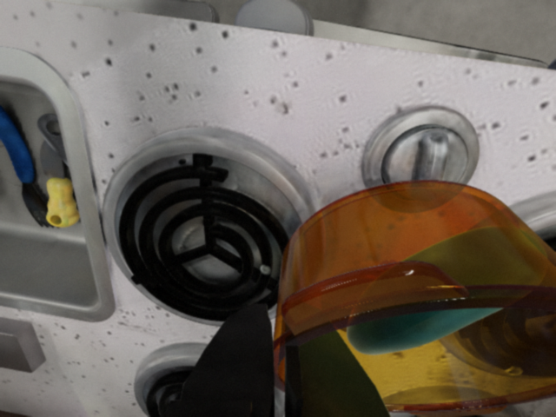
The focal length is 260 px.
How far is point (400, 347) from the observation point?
8.7 cm

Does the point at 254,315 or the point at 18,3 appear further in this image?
the point at 18,3

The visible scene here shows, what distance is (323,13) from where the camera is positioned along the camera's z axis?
1.971 ft

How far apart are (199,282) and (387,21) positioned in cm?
70.7

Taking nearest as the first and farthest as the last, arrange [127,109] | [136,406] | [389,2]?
[127,109]
[136,406]
[389,2]

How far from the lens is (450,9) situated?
1.887ft

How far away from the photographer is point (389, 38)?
0.729ft

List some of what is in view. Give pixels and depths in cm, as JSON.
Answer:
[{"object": "blue handled utensil", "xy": [30, 196], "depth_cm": 23.7}, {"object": "knife", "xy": [58, 192], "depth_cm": 22.2}]

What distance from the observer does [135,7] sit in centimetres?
23.1

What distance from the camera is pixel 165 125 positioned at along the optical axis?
0.451 feet

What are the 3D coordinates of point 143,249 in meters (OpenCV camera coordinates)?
(-0.077, 0.024, 0.150)

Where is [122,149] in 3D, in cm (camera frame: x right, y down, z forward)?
(-8.6, -3.3, 14.5)

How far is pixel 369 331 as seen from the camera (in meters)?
0.09

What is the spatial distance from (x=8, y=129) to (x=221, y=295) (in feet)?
0.72

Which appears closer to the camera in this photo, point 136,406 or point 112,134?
point 112,134

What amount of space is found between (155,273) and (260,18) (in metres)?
0.17

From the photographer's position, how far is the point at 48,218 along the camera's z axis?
0.23 metres

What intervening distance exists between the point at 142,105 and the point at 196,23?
0.05m
